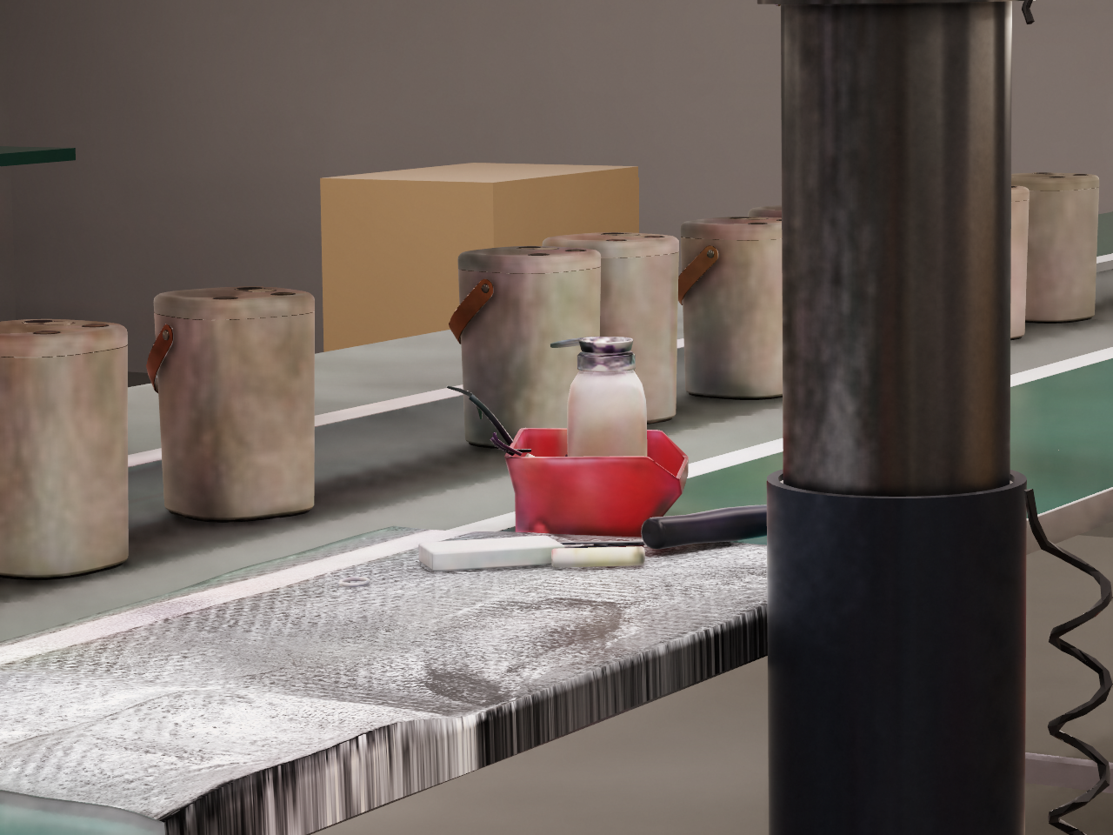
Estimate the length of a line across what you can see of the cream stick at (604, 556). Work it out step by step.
Physical size: about 6.2 cm
Opposite edges: (551, 558), (645, 556)
Apparent size = sqrt((645 - 551)^2 + (558 - 556)^2) = 94 px
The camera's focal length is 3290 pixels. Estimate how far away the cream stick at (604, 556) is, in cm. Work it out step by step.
Depth = focal length * physical size / apparent size = 3290 * 6.2 / 94 = 217.0 cm
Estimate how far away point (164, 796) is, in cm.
157.4
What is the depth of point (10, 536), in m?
2.271
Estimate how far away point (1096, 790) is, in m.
1.938
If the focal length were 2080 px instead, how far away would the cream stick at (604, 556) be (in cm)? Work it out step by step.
Depth = focal length * physical size / apparent size = 2080 * 6.2 / 94 = 137.2 cm
